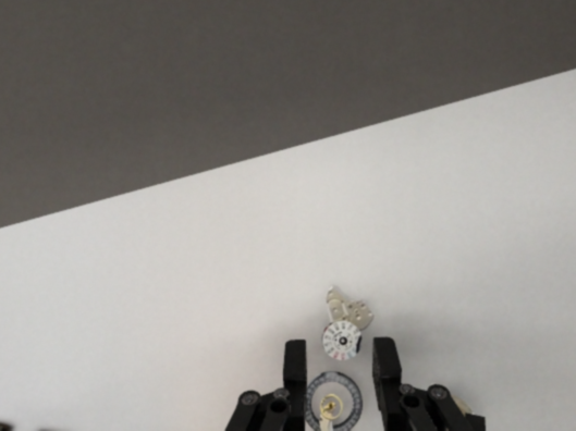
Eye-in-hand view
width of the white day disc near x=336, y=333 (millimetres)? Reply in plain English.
The estimated width of the white day disc near x=336, y=333 is 17mm.

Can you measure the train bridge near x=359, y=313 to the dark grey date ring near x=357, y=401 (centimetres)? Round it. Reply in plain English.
The straight-line distance between the train bridge near x=359, y=313 and the dark grey date ring near x=357, y=401 is 4cm.

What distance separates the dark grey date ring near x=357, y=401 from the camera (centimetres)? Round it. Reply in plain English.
The dark grey date ring near x=357, y=401 is at a depth of 19cm.

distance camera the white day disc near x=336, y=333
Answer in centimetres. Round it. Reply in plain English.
From the viewpoint of this photo, the white day disc near x=336, y=333 is 19cm away.

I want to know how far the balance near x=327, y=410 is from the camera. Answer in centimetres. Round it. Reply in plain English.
The estimated depth of the balance near x=327, y=410 from the camera is 19cm.

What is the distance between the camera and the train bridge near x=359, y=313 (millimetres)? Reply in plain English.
In this image, the depth of the train bridge near x=359, y=313 is roughly 193mm.

